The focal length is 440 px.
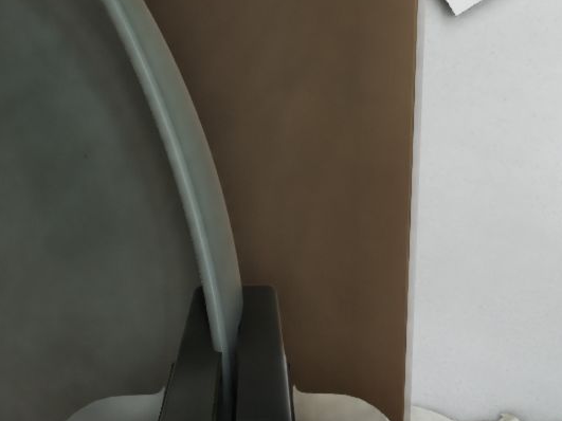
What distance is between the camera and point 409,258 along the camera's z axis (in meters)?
0.091

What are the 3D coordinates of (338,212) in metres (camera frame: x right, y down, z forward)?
(0.012, 0.000, 0.093)

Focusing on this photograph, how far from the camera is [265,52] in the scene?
8.9 cm

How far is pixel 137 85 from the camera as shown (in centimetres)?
8.9

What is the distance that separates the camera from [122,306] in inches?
4.46

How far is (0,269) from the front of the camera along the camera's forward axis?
0.128 m

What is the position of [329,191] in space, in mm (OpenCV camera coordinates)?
(10, -4, 92)

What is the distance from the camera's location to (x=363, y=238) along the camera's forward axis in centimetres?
9.2

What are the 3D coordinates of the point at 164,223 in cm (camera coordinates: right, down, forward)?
(-2.7, 0.3, 10.0)

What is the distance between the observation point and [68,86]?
101mm

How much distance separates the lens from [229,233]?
71mm

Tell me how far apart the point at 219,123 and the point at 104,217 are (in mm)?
38

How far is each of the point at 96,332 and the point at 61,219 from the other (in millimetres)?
32

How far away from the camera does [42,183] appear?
0.112 metres

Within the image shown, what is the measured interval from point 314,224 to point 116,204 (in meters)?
0.048
